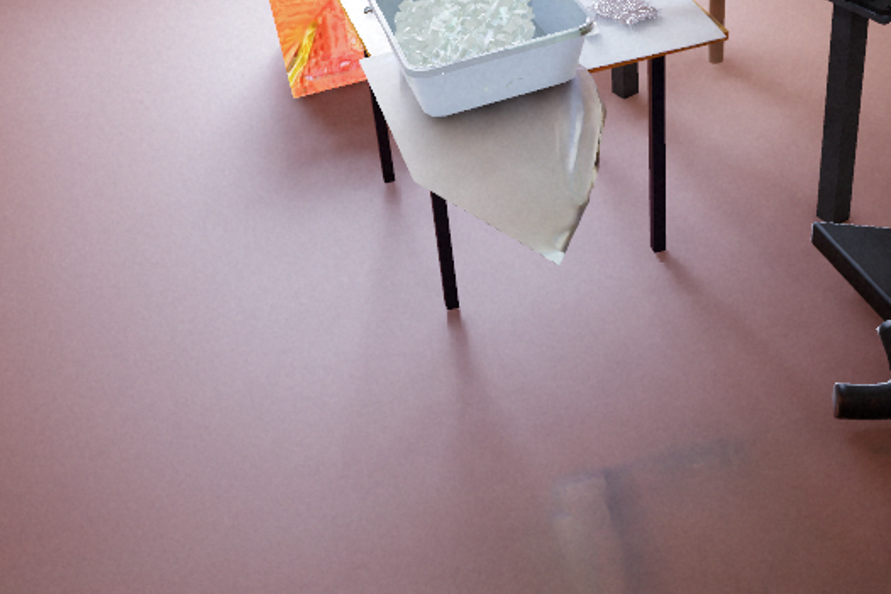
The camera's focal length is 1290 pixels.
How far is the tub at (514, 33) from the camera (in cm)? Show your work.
Actual size ~ 30.7 cm
Opposite edges: (392, 52), (578, 0)
Size in the image = sqrt((578 - 392)**2 + (52 - 0)**2) = 193 px
Distance from the camera = focal length * actual size / size in the image = 1290 * 30.7 / 193 = 205.2 cm
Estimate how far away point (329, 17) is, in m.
3.016
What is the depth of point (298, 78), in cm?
308.5
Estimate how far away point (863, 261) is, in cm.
218.2
